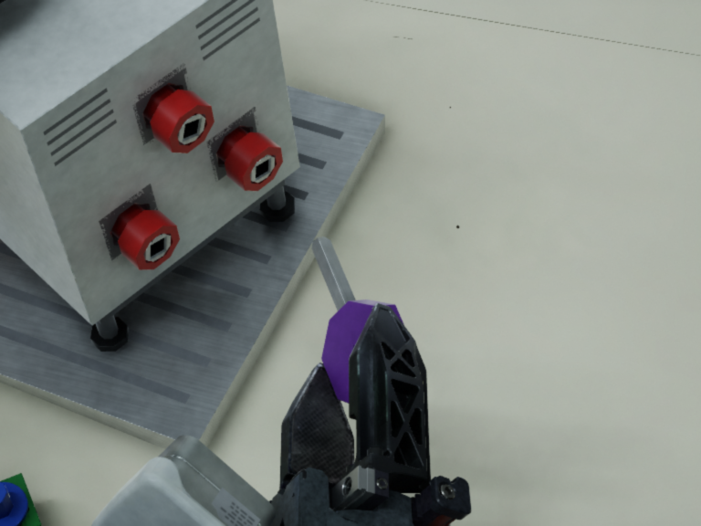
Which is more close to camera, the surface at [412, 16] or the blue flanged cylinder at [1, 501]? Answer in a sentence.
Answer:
Of the two, the surface at [412, 16] and the blue flanged cylinder at [1, 501], the one nearest the camera is the blue flanged cylinder at [1, 501].
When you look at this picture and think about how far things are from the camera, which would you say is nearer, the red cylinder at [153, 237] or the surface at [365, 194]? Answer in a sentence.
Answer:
Out of the red cylinder at [153, 237] and the surface at [365, 194], closest to the camera is the red cylinder at [153, 237].
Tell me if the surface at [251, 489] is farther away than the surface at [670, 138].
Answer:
no
